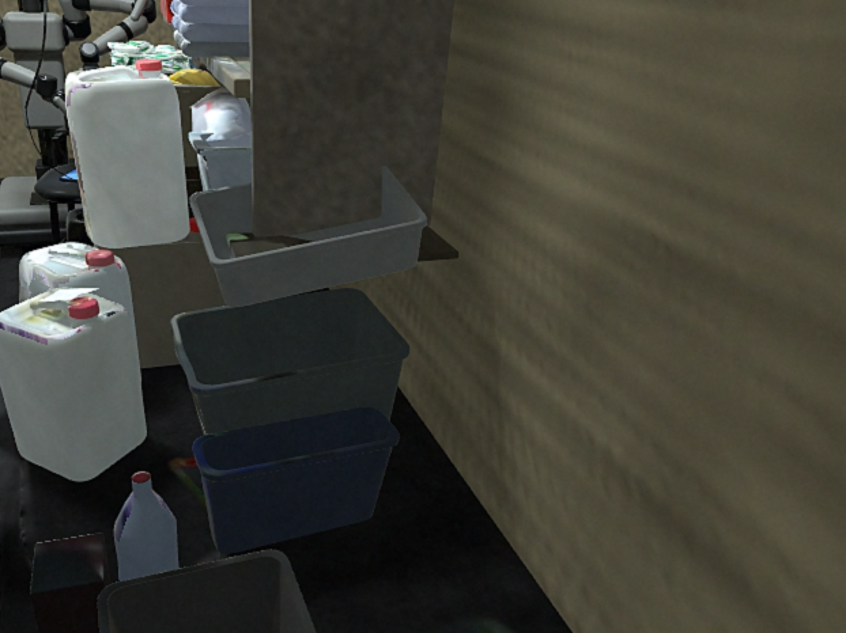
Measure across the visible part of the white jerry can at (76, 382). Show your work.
Actual span ~ 30.7 cm
Opposite edges: (4, 397), (139, 370)
Apparent span = sqrt((139 - 4)**2 + (397 - 370)**2) = 138 px
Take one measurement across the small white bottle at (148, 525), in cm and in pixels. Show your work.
Actual span ~ 11.5 cm
Opposite edges: (114, 527), (176, 524)
Apparent span = sqrt((176 - 114)**2 + (527 - 524)**2) = 62 px
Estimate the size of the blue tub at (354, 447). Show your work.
Actual span ~ 39.7 cm
Opposite edges: (205, 497), (390, 455)
Apparent span = sqrt((390 - 205)**2 + (497 - 455)**2) = 190 px
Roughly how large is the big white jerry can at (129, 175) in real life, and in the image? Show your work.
Actual span ~ 46.6 cm
Opposite edges: (118, 65), (137, 245)
Apparent span = sqrt((137 - 118)**2 + (245 - 65)**2) = 181 px
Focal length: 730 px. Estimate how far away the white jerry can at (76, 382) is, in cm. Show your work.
Depth = focal length * actual span / apparent span = 730 * 30.7 / 138 = 162.4 cm
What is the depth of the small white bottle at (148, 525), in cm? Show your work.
Depth = focal length * actual span / apparent span = 730 * 11.5 / 62 = 135.4 cm
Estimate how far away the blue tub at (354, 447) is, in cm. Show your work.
Depth = focal length * actual span / apparent span = 730 * 39.7 / 190 = 152.5 cm
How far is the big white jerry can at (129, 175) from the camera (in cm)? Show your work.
Depth = focal length * actual span / apparent span = 730 * 46.6 / 181 = 187.9 cm
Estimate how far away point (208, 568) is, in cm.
126.1
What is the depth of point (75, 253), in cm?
192.2
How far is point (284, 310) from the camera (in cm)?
188.2
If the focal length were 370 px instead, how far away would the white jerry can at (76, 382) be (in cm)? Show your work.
Depth = focal length * actual span / apparent span = 370 * 30.7 / 138 = 82.3 cm
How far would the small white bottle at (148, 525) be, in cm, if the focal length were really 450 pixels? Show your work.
Depth = focal length * actual span / apparent span = 450 * 11.5 / 62 = 83.5 cm
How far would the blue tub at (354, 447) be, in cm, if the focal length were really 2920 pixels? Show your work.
Depth = focal length * actual span / apparent span = 2920 * 39.7 / 190 = 610.1 cm
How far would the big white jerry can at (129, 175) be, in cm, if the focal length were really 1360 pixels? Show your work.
Depth = focal length * actual span / apparent span = 1360 * 46.6 / 181 = 350.1 cm
